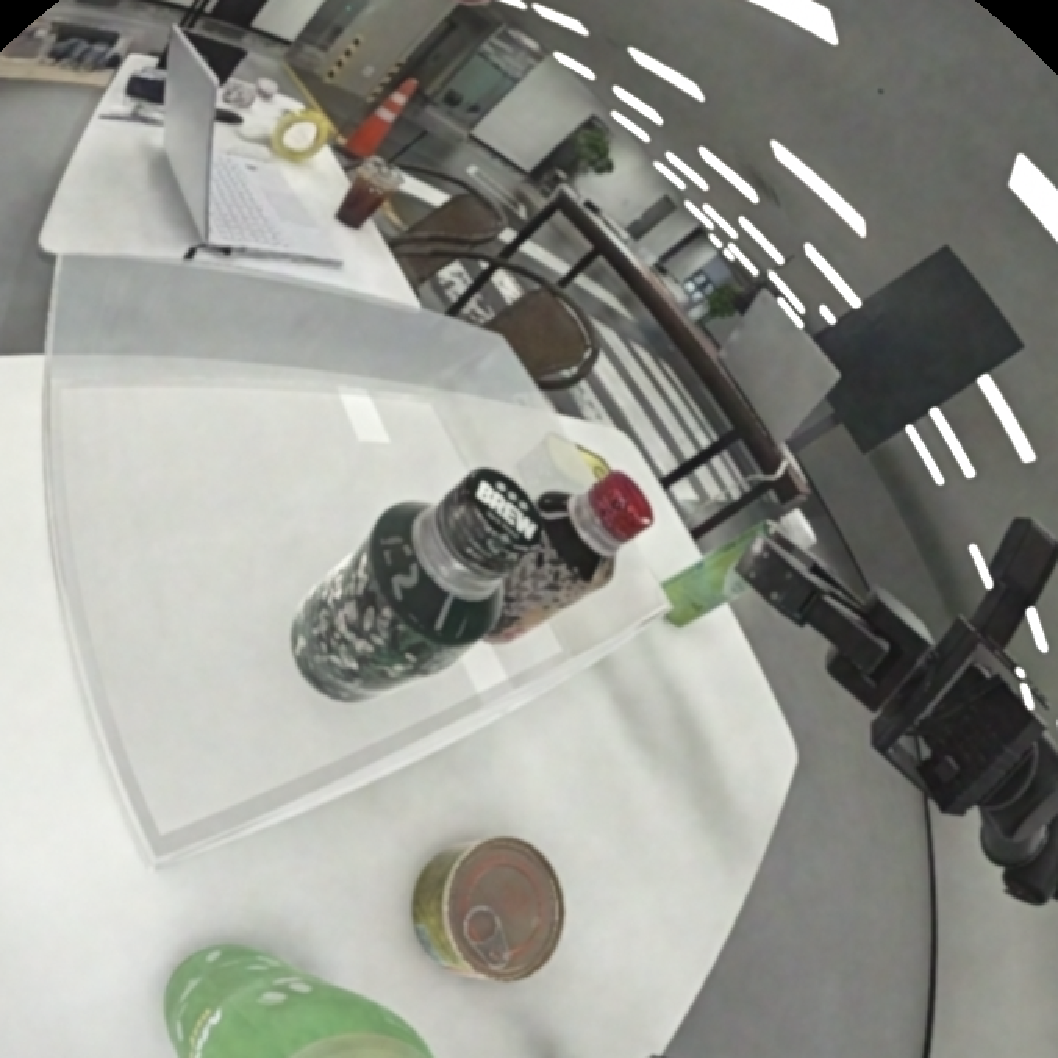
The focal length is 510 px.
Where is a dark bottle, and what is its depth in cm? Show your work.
Pixel: (349, 630)
Edges: (350, 554), (451, 665)
Size in the image = sqrt((451 - 350)**2 + (665 - 554)**2) = 150 px
Actual size ~ 6.0 cm
Depth = focal length * actual size / size in the image = 510 * 6.0 / 150 = 20.4 cm
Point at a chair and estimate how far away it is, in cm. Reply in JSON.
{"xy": [558, 343], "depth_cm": 127.6}
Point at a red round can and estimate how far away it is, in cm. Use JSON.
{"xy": [469, 922], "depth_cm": 20.0}
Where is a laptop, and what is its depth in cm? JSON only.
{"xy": [207, 180], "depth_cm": 36.7}
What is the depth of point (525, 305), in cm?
129.7
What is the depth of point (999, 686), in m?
0.215
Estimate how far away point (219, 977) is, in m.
0.102
